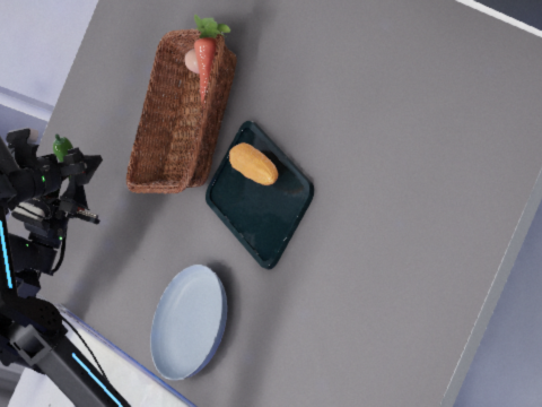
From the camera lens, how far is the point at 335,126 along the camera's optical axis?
171.94 inches

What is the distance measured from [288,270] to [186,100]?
19.31 inches

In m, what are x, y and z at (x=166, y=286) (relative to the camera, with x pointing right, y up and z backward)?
(-0.178, -0.142, -4.635)

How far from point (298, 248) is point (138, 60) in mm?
704

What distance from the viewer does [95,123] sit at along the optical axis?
4.97 meters

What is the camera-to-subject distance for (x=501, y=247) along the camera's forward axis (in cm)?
395.5

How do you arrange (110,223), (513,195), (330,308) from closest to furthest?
(513,195) → (330,308) → (110,223)

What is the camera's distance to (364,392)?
4.12 m

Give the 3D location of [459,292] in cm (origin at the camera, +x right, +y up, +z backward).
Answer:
(27.7, -13.1, -400.5)

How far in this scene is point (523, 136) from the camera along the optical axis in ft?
13.07

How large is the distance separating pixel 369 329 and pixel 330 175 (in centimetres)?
30.9

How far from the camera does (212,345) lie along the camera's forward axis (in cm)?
442.7

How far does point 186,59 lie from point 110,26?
38.8cm

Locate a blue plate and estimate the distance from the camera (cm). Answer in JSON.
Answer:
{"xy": [173, 353], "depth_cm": 455.4}

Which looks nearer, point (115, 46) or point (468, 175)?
point (468, 175)

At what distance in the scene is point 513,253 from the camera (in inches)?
155.57

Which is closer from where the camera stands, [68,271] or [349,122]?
[349,122]

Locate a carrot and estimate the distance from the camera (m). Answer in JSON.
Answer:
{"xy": [201, 49], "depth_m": 4.595}

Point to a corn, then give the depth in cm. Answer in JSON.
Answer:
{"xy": [264, 174], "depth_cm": 440.9}

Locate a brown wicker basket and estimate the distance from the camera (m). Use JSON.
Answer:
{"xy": [143, 165], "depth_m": 4.717}

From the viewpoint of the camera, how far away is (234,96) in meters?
4.63
